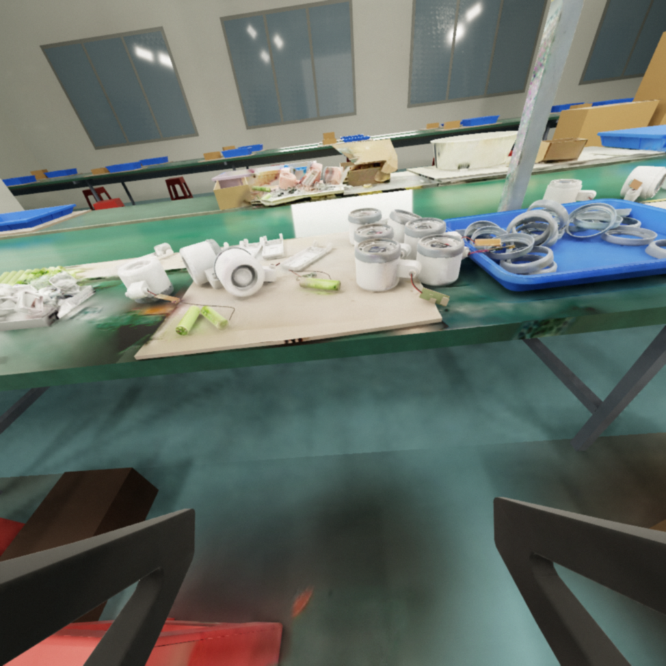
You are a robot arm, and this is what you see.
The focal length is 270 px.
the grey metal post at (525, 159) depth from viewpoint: 47 cm
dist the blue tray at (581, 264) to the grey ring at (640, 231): 15 cm
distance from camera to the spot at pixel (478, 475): 83 cm
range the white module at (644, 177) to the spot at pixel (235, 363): 85 cm
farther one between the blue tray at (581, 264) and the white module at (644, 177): the white module
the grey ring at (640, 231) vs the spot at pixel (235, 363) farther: the grey ring at (640, 231)
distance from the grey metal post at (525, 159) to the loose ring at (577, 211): 13 cm
